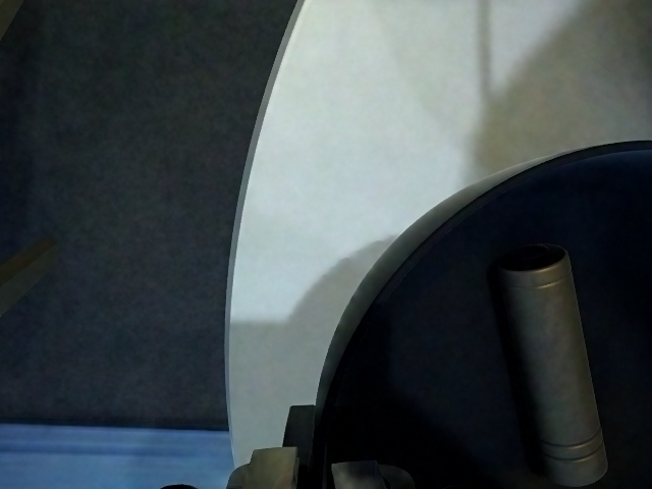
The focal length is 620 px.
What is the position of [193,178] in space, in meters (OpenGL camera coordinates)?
(-0.222, 0.110, -1.041)

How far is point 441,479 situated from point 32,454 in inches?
41.52

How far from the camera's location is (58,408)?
1.095 meters

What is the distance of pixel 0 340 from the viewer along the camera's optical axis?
1.050m

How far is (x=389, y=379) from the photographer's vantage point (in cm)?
22.4

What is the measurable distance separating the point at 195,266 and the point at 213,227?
7.5cm

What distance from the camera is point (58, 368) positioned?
1.078 meters

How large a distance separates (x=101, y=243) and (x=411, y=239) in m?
0.969

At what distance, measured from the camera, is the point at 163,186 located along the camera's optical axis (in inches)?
40.78

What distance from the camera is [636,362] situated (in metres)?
0.241

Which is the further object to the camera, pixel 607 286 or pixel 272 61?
pixel 272 61

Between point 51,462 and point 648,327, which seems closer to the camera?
point 648,327

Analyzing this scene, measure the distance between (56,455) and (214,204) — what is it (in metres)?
0.526

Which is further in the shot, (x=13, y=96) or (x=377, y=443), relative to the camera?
(x=13, y=96)

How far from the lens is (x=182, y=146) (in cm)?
102.6

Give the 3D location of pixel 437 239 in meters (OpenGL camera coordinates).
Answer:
(0.026, 0.001, -0.146)

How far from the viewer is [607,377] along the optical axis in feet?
0.799
